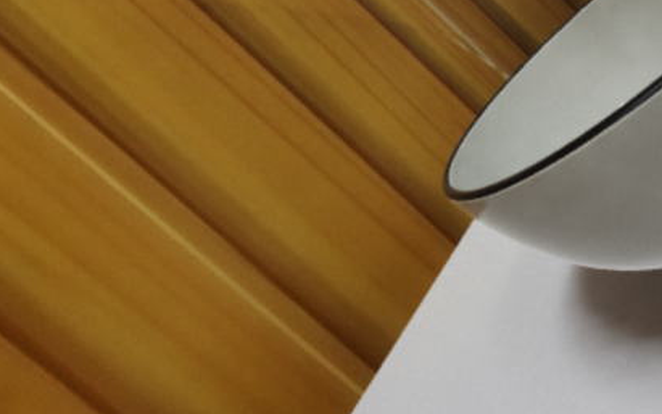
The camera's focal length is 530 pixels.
how far past pixel (661, 33) is pixel (472, 300), depth-wise
(Unit: m) -> 0.093 m
please estimate depth for pixel (559, 174)
(Unit: m) -> 0.095 m
What distance is pixel (574, 356) from the camera at, in m? -> 0.162 m
closer to camera: pixel (585, 182) or pixel (464, 300)? -> pixel (585, 182)
Give me the depth of pixel (537, 327). (Unit: m) -> 0.191 m
Next, the distance between pixel (559, 174) and pixel (537, 327). (Unit: m) -> 0.114 m
